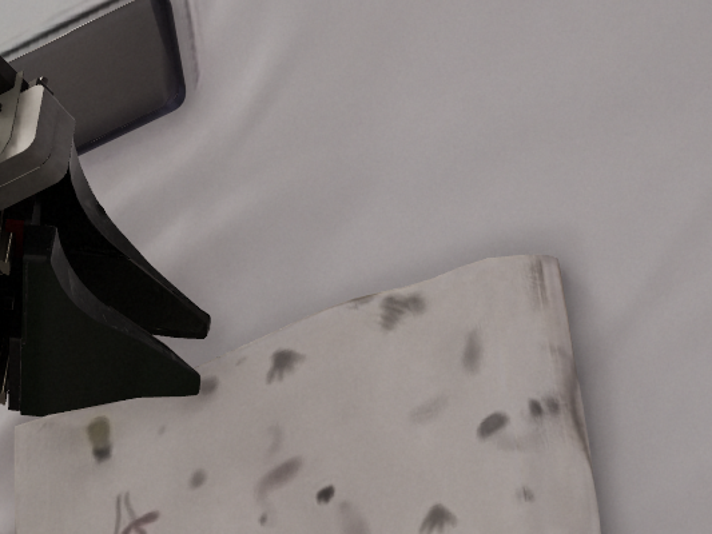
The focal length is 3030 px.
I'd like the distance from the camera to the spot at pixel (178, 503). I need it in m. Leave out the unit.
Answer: 1.40
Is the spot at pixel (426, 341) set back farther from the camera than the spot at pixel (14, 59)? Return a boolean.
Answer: false
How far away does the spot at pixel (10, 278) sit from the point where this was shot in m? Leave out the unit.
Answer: 1.35
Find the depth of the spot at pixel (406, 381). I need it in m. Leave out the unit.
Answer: 1.35
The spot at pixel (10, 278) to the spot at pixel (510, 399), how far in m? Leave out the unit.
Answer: 0.23
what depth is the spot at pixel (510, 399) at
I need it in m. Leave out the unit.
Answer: 1.32
